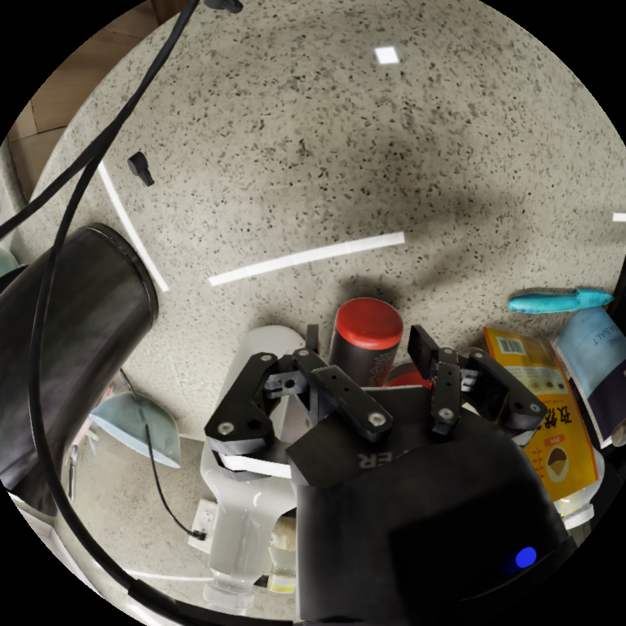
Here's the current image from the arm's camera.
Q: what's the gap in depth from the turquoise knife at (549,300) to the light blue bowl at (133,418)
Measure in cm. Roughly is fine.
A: 18cm
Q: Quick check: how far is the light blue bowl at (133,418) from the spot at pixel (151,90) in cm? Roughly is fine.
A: 46cm
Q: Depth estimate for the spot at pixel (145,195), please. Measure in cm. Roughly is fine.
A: 15cm
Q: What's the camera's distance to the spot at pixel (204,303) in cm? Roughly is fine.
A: 21cm
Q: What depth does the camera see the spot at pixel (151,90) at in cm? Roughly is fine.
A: 9cm
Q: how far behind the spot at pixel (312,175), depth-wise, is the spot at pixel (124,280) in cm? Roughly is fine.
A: 3cm
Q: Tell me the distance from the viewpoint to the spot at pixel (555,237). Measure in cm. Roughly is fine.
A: 12cm
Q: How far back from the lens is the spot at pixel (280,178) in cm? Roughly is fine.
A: 14cm
